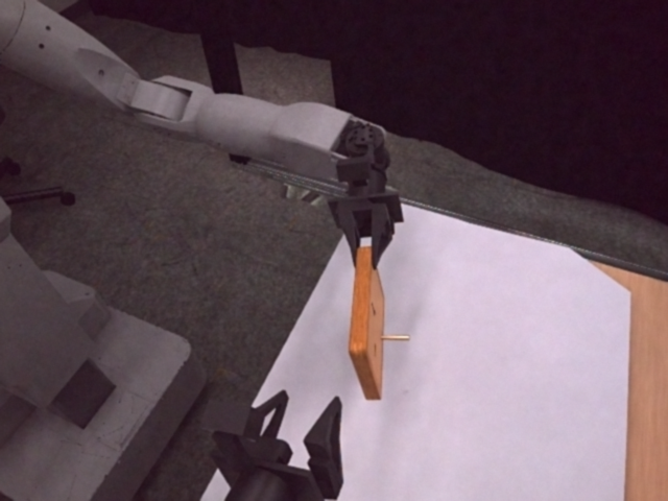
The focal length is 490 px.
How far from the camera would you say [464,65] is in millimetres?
1891

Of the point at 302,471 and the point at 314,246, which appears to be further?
the point at 314,246

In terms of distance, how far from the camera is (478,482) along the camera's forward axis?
647 millimetres

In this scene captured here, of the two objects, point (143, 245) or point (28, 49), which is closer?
point (28, 49)

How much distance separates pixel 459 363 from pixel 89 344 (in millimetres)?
823

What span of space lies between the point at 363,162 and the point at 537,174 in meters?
1.591

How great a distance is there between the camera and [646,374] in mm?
762

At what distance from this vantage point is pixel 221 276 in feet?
5.863

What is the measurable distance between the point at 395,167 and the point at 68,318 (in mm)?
1482

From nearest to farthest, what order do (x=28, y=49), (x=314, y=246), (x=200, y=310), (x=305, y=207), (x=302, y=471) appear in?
(x=302, y=471)
(x=28, y=49)
(x=200, y=310)
(x=314, y=246)
(x=305, y=207)

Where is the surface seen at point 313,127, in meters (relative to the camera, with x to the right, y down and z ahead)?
(-0.033, -0.196, 0.779)

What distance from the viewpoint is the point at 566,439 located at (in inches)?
26.71

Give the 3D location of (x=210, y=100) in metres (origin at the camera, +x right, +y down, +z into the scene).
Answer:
(-0.219, -0.266, 0.865)

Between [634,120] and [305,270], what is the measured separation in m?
1.261

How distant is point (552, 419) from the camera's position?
697mm

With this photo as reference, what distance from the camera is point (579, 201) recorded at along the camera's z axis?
1.983m

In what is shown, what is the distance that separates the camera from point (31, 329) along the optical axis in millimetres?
937

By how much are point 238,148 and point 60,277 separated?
82.2cm

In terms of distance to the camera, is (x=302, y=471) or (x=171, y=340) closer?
(x=302, y=471)

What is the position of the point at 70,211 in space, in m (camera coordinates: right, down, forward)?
(-1.090, -0.162, 2.017)

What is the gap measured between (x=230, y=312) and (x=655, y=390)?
1.269m

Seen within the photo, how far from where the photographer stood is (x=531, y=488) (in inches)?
25.20

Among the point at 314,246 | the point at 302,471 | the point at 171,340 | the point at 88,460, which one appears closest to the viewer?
the point at 302,471
